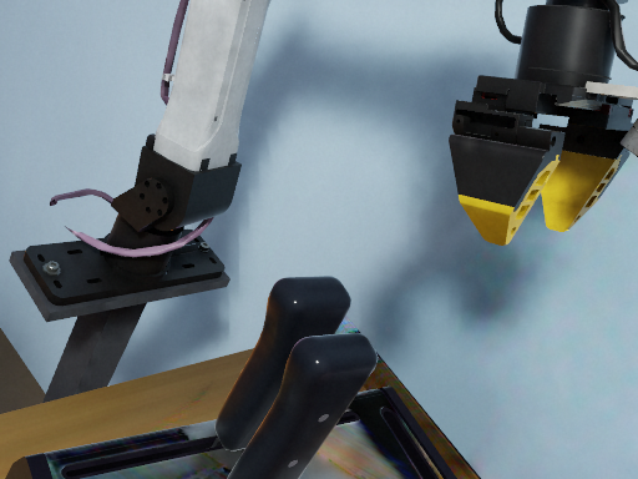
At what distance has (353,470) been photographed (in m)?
0.334

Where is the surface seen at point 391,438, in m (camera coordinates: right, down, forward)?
(0.039, 0.106, 0.365)

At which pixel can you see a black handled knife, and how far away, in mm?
[295, 433], 242 mm

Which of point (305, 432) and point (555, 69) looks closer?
point (305, 432)

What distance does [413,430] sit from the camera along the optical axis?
14.77 inches

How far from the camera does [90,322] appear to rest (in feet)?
2.337

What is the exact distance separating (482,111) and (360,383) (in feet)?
0.706

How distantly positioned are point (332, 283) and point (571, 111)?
0.247 meters

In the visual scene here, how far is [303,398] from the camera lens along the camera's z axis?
0.228 metres

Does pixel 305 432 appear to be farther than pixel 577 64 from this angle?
No

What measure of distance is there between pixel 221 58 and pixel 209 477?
14.12 inches

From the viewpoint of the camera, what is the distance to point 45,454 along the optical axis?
0.266 metres

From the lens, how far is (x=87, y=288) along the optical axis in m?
0.624

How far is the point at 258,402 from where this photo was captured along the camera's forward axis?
285mm

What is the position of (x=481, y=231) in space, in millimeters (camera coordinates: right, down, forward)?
(99, -5, 420)

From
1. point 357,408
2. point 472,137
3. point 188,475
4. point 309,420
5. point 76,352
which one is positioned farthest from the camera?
point 76,352

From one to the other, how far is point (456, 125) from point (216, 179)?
0.263 meters

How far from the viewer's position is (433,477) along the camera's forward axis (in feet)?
1.180
